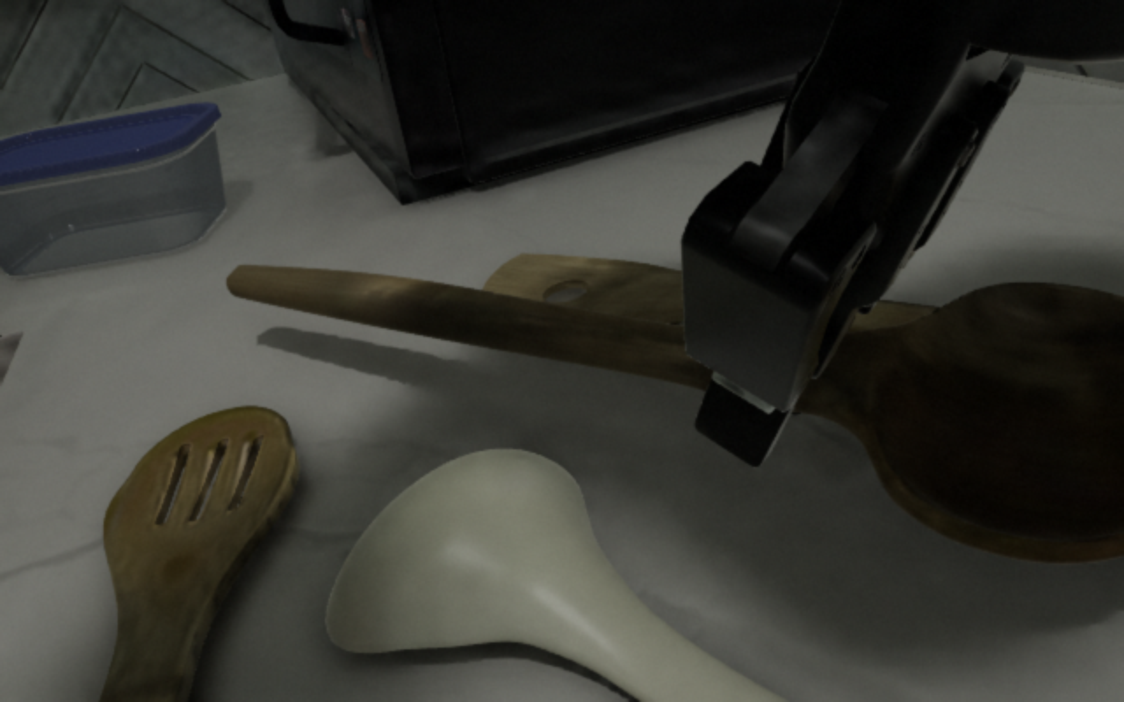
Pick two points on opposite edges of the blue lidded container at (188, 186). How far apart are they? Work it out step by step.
Physical size ≈ 6.0 cm
Edges: (100, 168), (128, 261)
Size in the image = sqrt((128 - 100)^2 + (261 - 168)^2) = 97 px
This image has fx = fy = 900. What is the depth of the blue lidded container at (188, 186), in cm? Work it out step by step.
Depth = focal length * physical size / size in the image = 900 * 6.0 / 97 = 55.7 cm
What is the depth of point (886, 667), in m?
0.206
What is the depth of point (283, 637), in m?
0.245
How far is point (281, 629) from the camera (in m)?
0.248
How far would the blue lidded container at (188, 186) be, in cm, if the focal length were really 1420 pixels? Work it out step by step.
Depth = focal length * physical size / size in the image = 1420 * 6.0 / 97 = 87.8 cm
